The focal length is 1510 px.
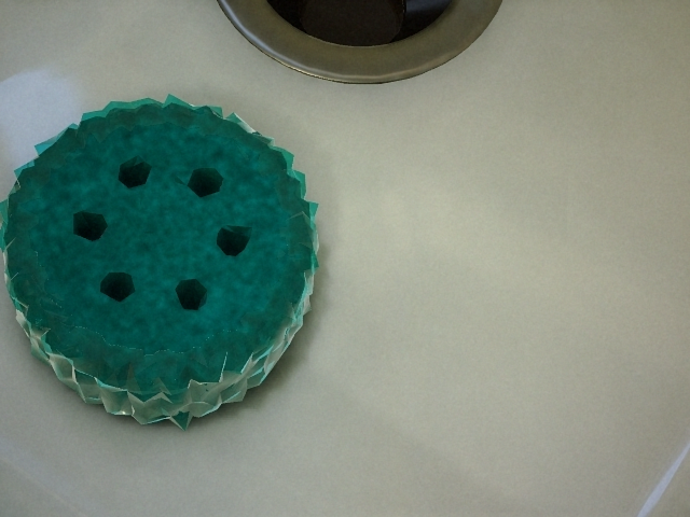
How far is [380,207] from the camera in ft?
1.734

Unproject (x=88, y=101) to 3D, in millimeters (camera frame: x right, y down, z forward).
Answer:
(-91, -56, 536)

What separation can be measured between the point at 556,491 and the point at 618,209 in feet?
0.344

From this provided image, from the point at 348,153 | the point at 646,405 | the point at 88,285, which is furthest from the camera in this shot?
the point at 348,153

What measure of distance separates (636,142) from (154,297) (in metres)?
0.187

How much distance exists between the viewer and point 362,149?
53.7 centimetres

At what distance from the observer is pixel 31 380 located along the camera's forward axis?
49.3 cm

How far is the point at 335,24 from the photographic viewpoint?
623 mm

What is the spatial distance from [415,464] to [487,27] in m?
0.170

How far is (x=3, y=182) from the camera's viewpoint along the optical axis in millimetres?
521

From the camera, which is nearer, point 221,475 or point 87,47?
point 221,475

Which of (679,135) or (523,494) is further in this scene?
(679,135)

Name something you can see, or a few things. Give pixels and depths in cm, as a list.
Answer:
- green scrubber (216, 239): 47.5 cm

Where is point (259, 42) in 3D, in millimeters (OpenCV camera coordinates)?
(-31, -79, 550)

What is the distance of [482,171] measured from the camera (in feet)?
1.756

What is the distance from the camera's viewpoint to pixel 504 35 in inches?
21.96

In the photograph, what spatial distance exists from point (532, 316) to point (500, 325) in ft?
0.037

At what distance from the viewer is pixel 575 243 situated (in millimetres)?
525
